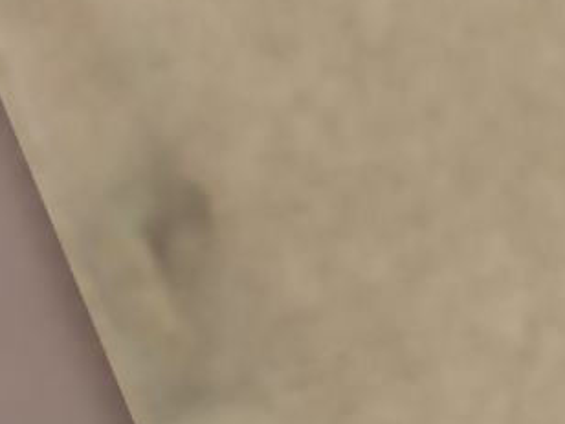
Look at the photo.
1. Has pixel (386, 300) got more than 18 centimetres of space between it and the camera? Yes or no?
no
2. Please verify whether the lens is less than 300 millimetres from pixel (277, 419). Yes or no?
yes
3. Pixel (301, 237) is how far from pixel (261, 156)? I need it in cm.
They're about 0.7 centimetres apart.
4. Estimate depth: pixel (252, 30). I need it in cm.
Around 13.5 centimetres.
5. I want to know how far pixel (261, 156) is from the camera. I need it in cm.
Approximately 13.7 centimetres.
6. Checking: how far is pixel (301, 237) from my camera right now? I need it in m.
It's roughly 0.138 metres from the lens.
